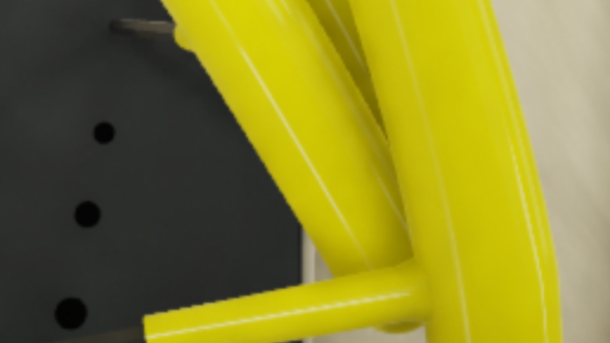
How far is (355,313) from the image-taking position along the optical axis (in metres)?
0.167

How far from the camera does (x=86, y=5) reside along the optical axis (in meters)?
0.253

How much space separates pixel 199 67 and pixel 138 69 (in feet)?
0.034

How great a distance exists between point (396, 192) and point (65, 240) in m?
0.098

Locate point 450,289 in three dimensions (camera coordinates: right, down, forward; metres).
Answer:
(0.015, 0.012, 0.164)

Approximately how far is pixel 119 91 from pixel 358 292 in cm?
10.0

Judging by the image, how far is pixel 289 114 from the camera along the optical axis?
164 millimetres

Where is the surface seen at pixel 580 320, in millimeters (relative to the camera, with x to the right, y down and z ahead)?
(57, 31, 326)

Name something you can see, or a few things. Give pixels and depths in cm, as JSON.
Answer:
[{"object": "small yellow wrench", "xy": [431, 109], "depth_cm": 15.9}]

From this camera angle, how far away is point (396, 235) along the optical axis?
17.0cm

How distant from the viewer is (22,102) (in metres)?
0.250

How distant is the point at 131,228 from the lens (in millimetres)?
259

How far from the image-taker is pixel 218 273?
10.44 inches

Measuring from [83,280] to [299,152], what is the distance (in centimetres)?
9.9

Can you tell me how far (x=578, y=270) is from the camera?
323 mm
